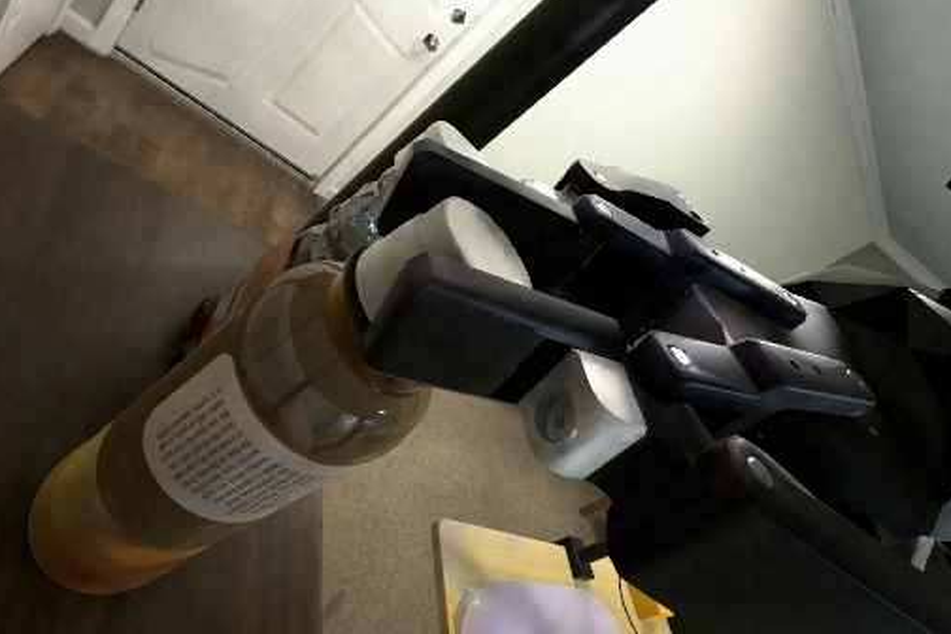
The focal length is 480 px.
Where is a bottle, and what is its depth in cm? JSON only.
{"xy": [238, 423], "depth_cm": 8.7}
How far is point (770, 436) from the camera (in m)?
0.095
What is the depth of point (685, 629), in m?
1.180
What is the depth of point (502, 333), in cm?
6.9
